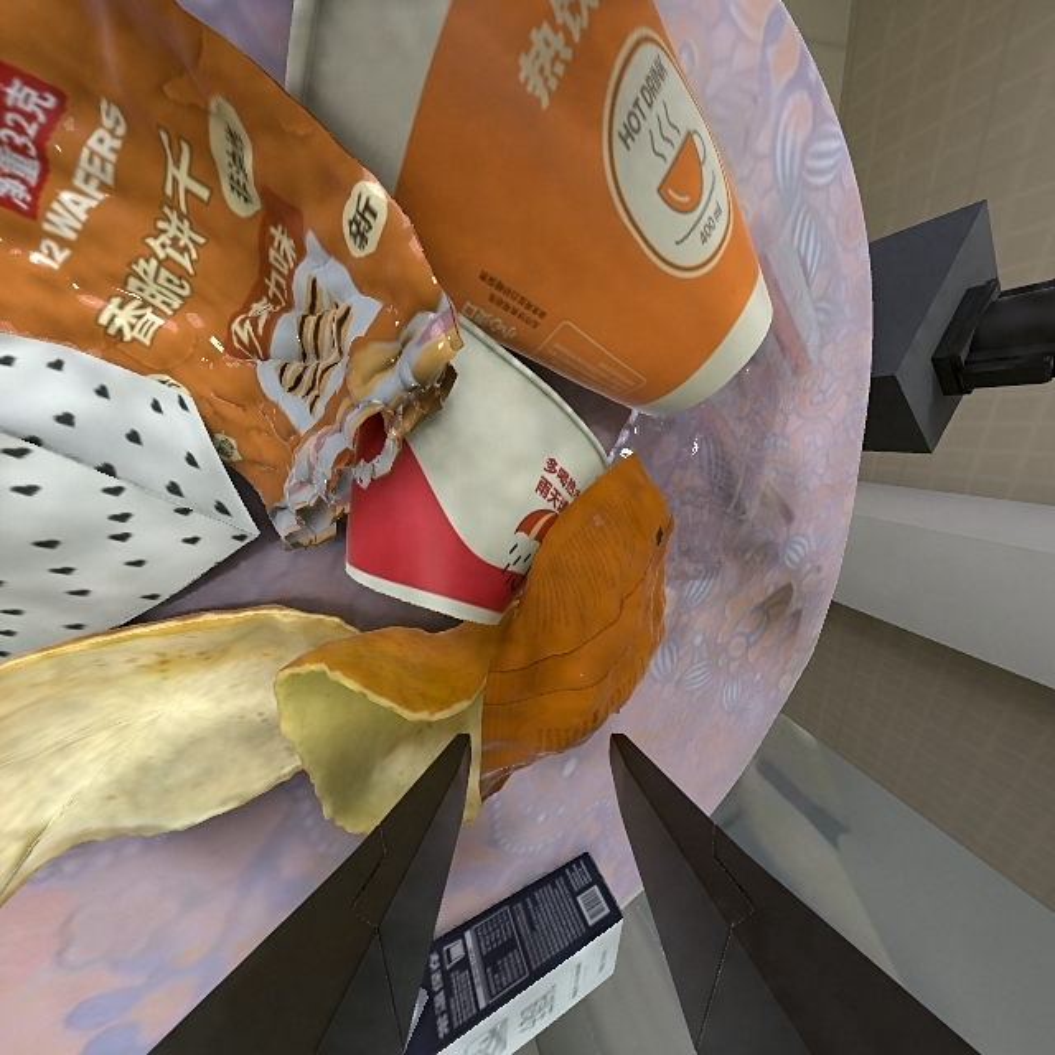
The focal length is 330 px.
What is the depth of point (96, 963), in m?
0.120
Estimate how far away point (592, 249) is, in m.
0.082
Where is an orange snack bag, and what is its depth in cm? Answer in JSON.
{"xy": [567, 618], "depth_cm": 10.0}
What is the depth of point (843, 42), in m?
0.961
